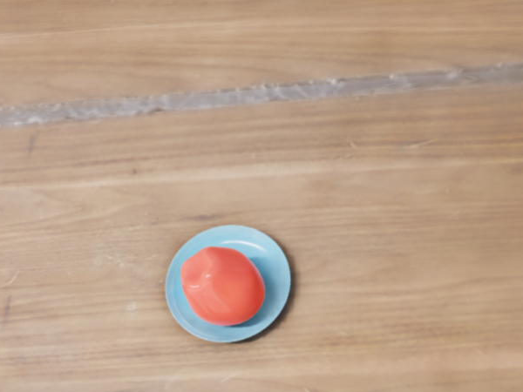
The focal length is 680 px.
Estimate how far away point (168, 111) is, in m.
0.616
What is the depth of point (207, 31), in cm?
65.2
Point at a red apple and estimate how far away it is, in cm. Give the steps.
Pixel: (224, 281)
Edges: (199, 250), (245, 320)
Size in pixels = sqrt((245 - 199)^2 + (320 - 250)^2) = 84 px
True size ≈ 6.2 cm
Depth = focal length * true size / size in pixels = 680 * 6.2 / 84 = 50.2 cm
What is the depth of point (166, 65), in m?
0.639
